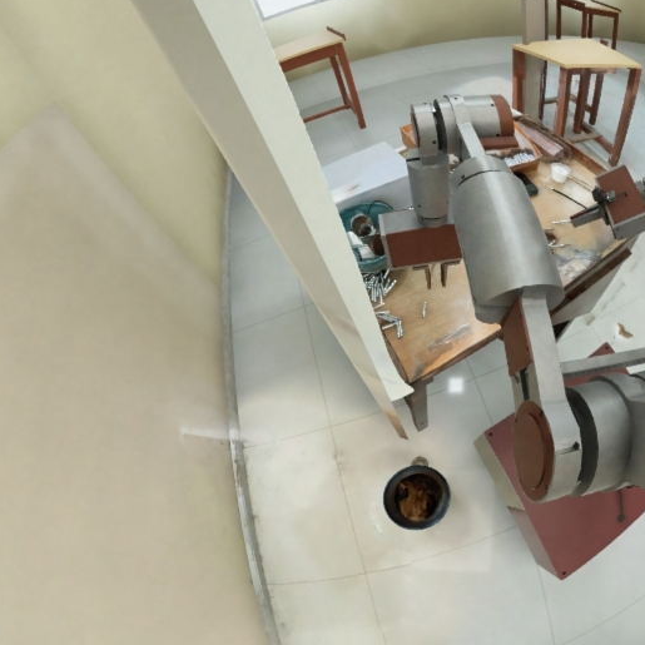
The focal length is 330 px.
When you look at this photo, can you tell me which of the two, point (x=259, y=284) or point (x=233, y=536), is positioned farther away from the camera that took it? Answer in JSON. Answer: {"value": "point (x=259, y=284)"}
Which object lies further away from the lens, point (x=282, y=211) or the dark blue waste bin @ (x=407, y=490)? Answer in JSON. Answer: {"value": "dark blue waste bin @ (x=407, y=490)"}
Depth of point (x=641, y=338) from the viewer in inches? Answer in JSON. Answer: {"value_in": 40.0}
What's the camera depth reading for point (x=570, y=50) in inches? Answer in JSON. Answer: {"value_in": 38.2}
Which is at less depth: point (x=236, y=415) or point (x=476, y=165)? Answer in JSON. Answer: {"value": "point (x=476, y=165)"}
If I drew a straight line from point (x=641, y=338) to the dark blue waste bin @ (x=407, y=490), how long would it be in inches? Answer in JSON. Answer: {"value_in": 51.4}
